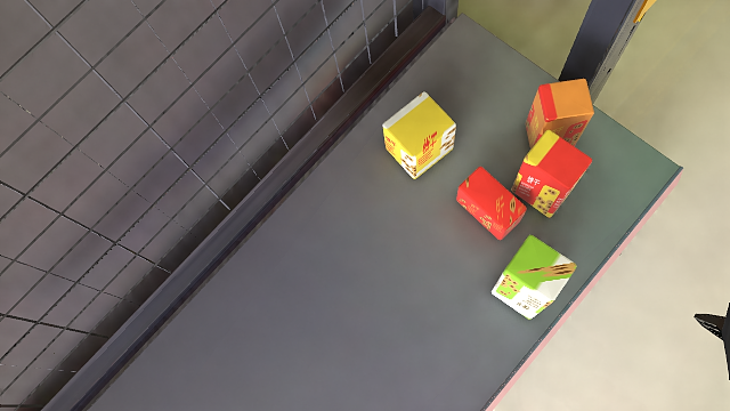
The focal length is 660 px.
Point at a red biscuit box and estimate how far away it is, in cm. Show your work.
Location: (552, 166)
Edges: (525, 156), (572, 189)
Span in the image = sqrt((572 - 525)^2 + (189 - 156)^2) = 57 px
Physical span ≈ 5.7 cm
Distance from the camera = focal length * physical span / span in the image = 660 * 5.7 / 57 = 66.0 cm
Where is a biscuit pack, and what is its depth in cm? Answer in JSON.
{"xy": [420, 133], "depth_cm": 72.1}
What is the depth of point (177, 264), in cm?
83.5
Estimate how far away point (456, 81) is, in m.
0.813
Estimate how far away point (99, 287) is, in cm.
71.9
